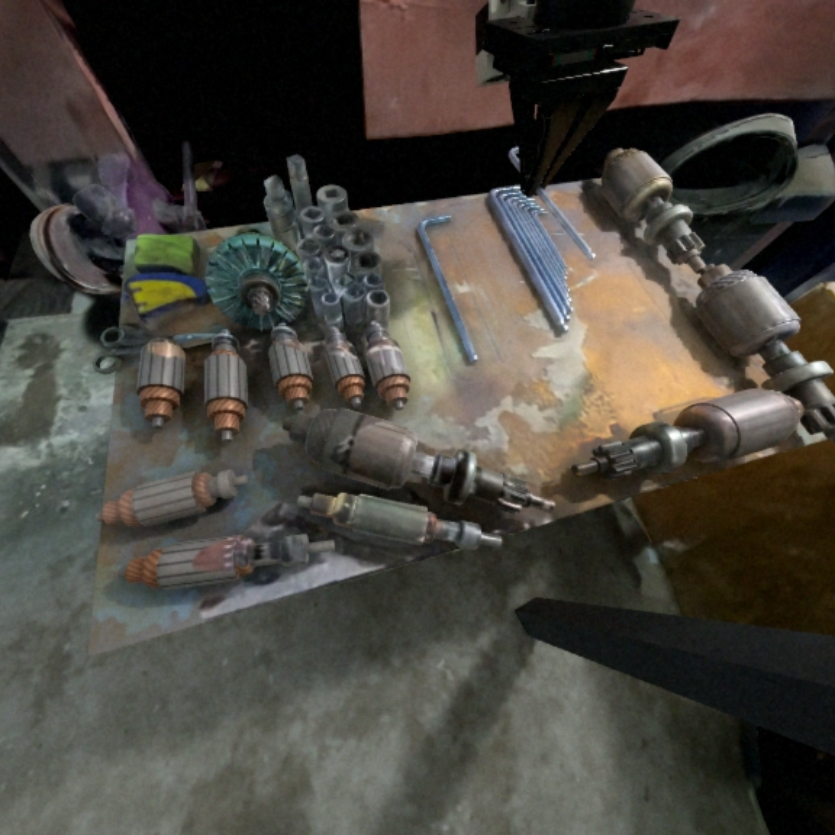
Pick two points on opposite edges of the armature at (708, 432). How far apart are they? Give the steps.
Actual size ≈ 18.6 cm
Opposite edges: (571, 470), (803, 407)
Apparent size = √((803 − 571)² + (470 − 407)²) = 240 px
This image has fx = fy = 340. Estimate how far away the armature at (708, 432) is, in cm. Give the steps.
Depth = focal length × actual size ÷ apparent size = 340 × 18.6 ÷ 240 = 26.4 cm
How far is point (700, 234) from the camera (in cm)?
65.9
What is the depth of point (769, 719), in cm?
22.1
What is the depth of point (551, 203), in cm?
27.4
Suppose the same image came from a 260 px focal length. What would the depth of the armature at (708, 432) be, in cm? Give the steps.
Depth = focal length × actual size ÷ apparent size = 260 × 18.6 ÷ 240 = 20.1 cm
